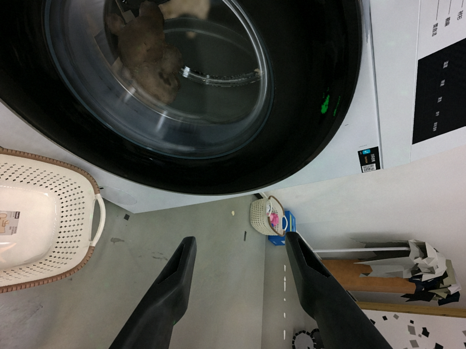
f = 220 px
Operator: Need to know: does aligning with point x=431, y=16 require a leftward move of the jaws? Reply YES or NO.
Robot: NO.
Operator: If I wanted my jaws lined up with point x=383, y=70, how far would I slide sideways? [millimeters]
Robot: 169 mm right.
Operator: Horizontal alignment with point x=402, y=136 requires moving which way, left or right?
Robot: Right.
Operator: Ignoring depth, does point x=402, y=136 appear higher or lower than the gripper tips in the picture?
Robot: Higher.
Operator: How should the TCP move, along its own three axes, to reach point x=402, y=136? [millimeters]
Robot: 251 mm right, 24 mm down and 256 mm forward.
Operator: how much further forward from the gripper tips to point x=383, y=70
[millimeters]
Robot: 209 mm.
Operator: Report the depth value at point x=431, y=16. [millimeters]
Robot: 214 mm.
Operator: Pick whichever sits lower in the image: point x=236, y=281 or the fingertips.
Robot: Point x=236, y=281.
